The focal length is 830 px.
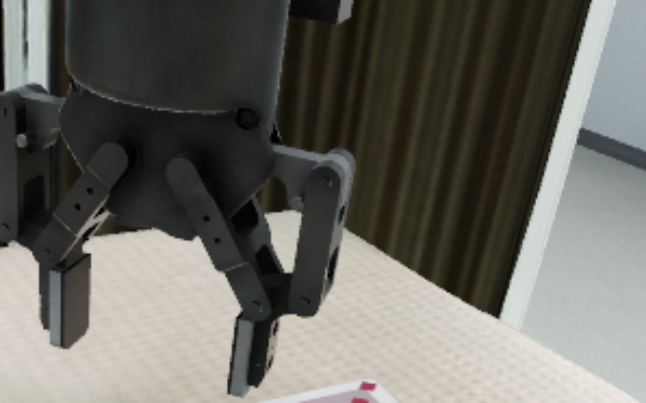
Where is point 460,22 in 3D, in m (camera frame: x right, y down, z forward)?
(0.149, -0.192, 0.927)

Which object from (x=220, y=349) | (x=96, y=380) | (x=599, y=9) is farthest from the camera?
(x=599, y=9)

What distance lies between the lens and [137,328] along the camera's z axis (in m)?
0.463

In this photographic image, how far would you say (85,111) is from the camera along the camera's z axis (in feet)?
0.991

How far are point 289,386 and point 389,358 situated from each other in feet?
0.230

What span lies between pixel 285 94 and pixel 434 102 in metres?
0.170

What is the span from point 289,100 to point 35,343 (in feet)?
1.881

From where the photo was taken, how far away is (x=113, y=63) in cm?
26.5

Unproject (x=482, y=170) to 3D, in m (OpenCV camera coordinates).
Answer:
(0.187, -0.036, 0.987)

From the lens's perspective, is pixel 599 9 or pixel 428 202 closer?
pixel 599 9

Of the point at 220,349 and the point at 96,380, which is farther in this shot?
the point at 220,349

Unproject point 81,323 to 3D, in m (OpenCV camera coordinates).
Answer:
(-0.104, 0.053, 0.351)

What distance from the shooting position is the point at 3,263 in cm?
51.3

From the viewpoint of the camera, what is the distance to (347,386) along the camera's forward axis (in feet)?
1.420

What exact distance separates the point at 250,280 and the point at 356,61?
0.666 meters

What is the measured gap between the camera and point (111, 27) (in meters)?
0.262

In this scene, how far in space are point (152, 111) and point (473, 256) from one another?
2.544ft

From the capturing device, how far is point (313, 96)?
95.7 cm

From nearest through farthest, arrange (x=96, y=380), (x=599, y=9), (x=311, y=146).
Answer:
(x=96, y=380) → (x=599, y=9) → (x=311, y=146)

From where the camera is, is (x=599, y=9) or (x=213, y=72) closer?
(x=213, y=72)

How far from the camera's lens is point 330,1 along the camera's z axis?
333 mm

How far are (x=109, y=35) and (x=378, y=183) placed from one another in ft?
2.432

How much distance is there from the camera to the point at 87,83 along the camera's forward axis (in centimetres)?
27.3
